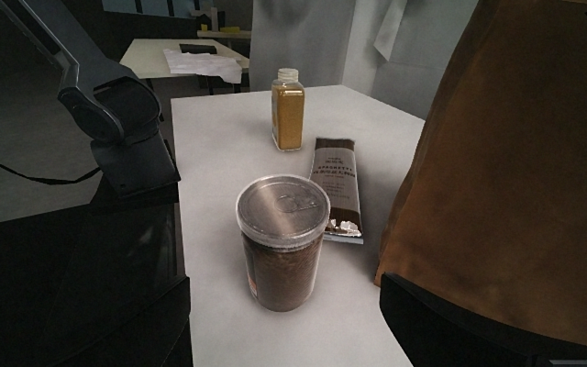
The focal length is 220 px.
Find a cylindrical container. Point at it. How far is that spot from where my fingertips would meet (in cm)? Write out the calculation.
Where the fingertips would meet: pixel (288, 288), depth ≈ 11.5 cm
Cylindrical container: pixel (285, 203), depth ≈ 17.2 cm
Ahead = object depth - fingertip depth = 17.2 - 11.5 = 5.7 cm
Right of the fingertips ≈ -0.3 cm
Down from the fingertips ≈ -4.0 cm
Straight-line distance = sqrt(ahead^2 + right^2 + down^2) = sqrt(5.7^2 + (-0.3)^2 + (-4.0)^2) = 7.0 cm
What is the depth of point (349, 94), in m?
0.874
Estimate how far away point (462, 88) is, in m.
0.122
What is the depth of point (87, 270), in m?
0.279
